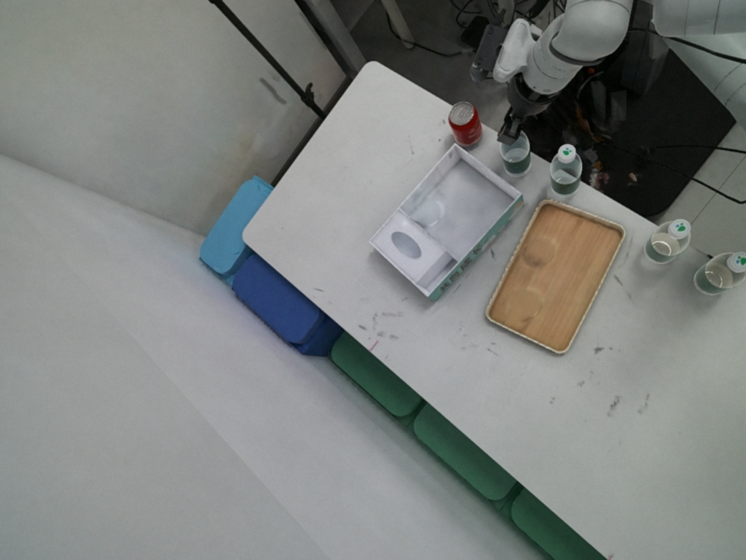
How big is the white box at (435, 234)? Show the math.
True span ≈ 30.4 cm
Edges: (402, 272), (492, 171)
Span in pixels = √((492 - 402)² + (272 - 171)²) = 135 px
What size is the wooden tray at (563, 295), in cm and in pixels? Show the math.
True span ≈ 30.1 cm
Edges: (523, 336), (585, 212)
Span in pixels = √((585 - 523)² + (336 - 212)²) = 139 px
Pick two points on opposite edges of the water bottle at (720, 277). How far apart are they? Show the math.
True span ≈ 6.3 cm
Edges: (709, 260), (727, 289)
Span in pixels = √((727 - 709)² + (289 - 260)²) = 34 px
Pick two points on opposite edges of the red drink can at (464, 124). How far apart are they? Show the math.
True span ≈ 6.4 cm
Edges: (451, 128), (479, 120)
Span in pixels = √((479 - 451)² + (128 - 120)²) = 29 px
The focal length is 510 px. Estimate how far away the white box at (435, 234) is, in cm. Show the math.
Depth = focal length × true span / span in pixels = 510 × 30.4 / 135 = 114.8 cm
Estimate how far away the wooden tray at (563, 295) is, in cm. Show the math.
Depth = focal length × true span / span in pixels = 510 × 30.1 / 139 = 110.4 cm
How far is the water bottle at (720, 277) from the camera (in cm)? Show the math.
Depth = focal length × true span / span in pixels = 510 × 6.3 / 34 = 94.5 cm
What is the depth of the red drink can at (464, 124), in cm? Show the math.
Depth = focal length × true span / span in pixels = 510 × 6.4 / 29 = 112.6 cm
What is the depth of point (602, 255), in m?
1.088
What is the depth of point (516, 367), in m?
1.110
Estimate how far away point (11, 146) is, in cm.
119.5
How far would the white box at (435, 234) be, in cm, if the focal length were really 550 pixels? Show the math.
Depth = focal length × true span / span in pixels = 550 × 30.4 / 135 = 123.9 cm
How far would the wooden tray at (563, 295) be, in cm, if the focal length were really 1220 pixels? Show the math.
Depth = focal length × true span / span in pixels = 1220 × 30.1 / 139 = 264.2 cm
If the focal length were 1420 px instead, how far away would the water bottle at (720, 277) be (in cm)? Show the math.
Depth = focal length × true span / span in pixels = 1420 × 6.3 / 34 = 263.1 cm
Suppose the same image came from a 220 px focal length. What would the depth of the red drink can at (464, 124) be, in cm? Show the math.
Depth = focal length × true span / span in pixels = 220 × 6.4 / 29 = 48.6 cm
